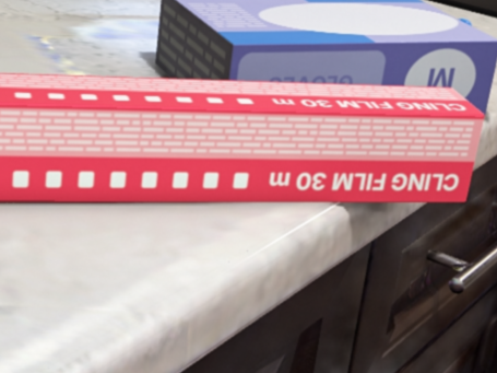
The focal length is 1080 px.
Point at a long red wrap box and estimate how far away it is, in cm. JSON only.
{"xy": [219, 126], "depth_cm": 54.4}
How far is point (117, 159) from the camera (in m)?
0.538
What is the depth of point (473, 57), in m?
0.716
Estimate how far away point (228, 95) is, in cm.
55.9
